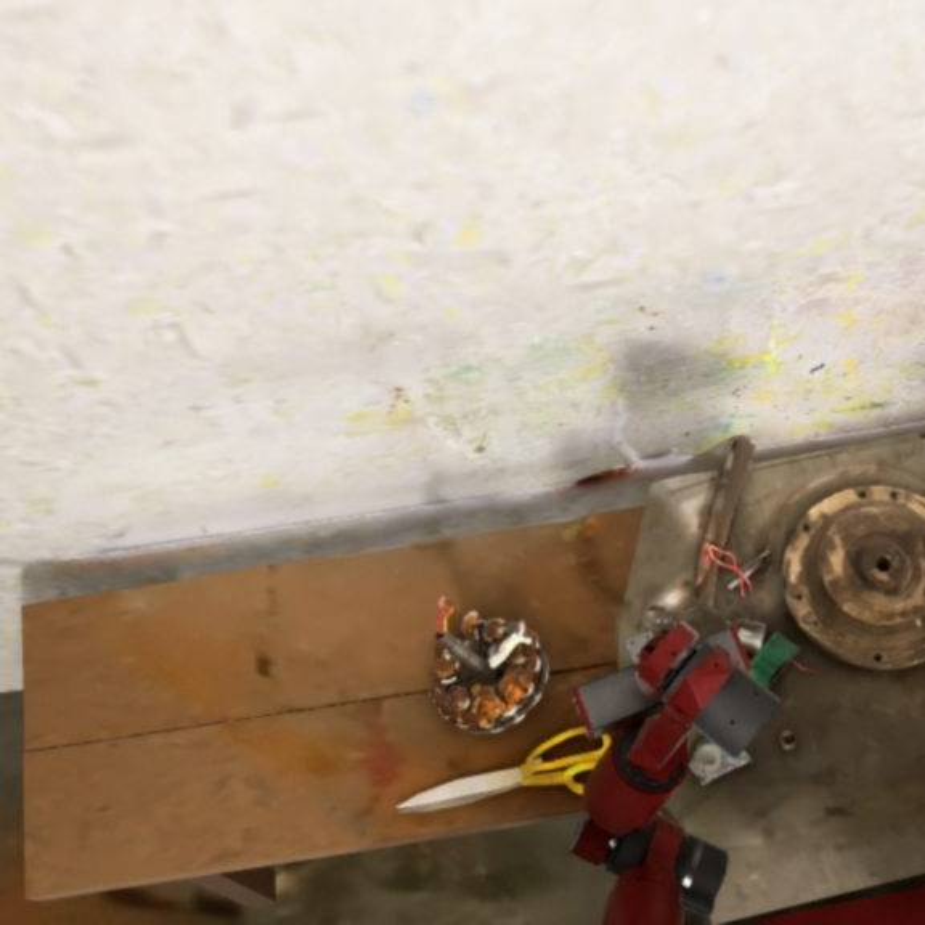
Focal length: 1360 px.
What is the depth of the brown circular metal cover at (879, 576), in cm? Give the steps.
Physical size ≈ 22.2 cm
Endpoints: (879, 486), (879, 669)
Apparent size = 669 − 486 = 183 px
Distance from the camera = focal length × physical size ÷ apparent size = 1360 × 22.2 ÷ 183 = 165.0 cm
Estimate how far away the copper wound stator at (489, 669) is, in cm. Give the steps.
Physical size ≈ 13.1 cm
Endpoints: (484, 733), (494, 618)
Apparent size = √((494 − 484)² + (733 − 618)²) = 115 px
Distance from the camera = focal length × physical size ÷ apparent size = 1360 × 13.1 ÷ 115 = 154.9 cm
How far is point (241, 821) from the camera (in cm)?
151.8
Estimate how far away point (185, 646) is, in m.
1.613
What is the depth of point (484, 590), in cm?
161.9
